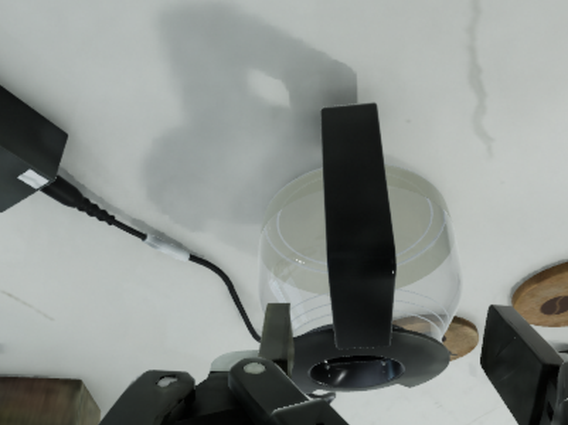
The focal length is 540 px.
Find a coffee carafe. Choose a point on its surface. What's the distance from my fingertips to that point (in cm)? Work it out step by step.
Where the fingertips would meet: at (385, 326), depth ≈ 17.2 cm
Coffee carafe: at (340, 276), depth ≈ 19.9 cm
Ahead = object depth − fingertip depth = 19.9 − 17.2 = 2.7 cm
Right of the fingertips ≈ -1.2 cm
Down from the fingertips ≈ -1.6 cm
Distance = √(ahead² + right² + down²) = √(2.7² + (-1.2)² + (-1.6)²) = 3.4 cm
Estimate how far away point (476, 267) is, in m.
0.388
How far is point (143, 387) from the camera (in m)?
0.111
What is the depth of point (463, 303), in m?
0.435
